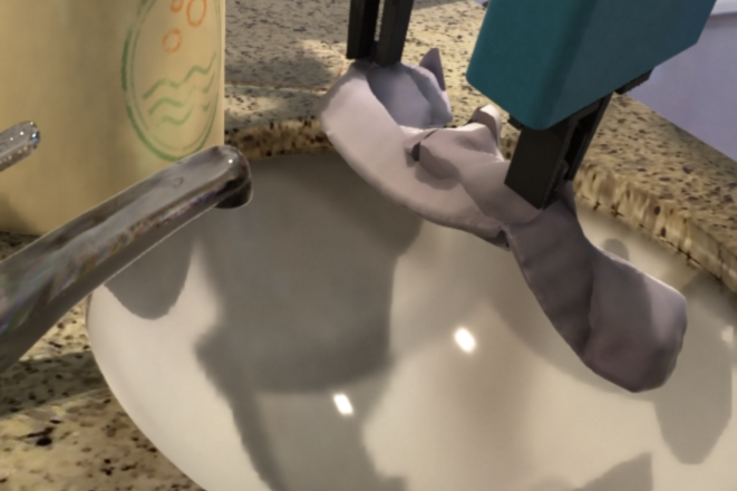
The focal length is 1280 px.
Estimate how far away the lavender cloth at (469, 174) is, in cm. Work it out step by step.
True span ≈ 25.2 cm
Edge pixels: (348, 68), (677, 357)
Apparent span = √((677 - 348)² + (357 - 68)²) = 438 px
Depth = focal length × true span / apparent span = 1280 × 25.2 / 438 = 73.6 cm
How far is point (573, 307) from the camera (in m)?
0.646
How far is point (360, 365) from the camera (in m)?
0.820
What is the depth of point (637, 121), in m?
0.855
